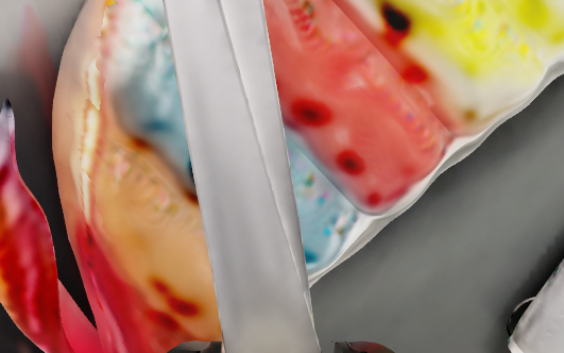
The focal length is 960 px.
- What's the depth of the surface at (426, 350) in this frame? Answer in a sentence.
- It's roughly 19.3 cm from the lens.
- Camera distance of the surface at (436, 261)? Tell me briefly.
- Somewhere near 18.4 cm.
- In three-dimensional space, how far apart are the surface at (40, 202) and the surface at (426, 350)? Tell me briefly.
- About 8.2 cm apart.
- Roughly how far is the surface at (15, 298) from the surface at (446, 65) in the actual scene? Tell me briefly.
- Somewhere around 7.4 cm.
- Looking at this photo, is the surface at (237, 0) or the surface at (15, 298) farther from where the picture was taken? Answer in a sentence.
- I think the surface at (15, 298).
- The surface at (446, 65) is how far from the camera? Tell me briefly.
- Roughly 14.4 cm from the viewpoint.
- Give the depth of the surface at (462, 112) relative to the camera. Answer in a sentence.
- I'd estimate 14.8 cm.
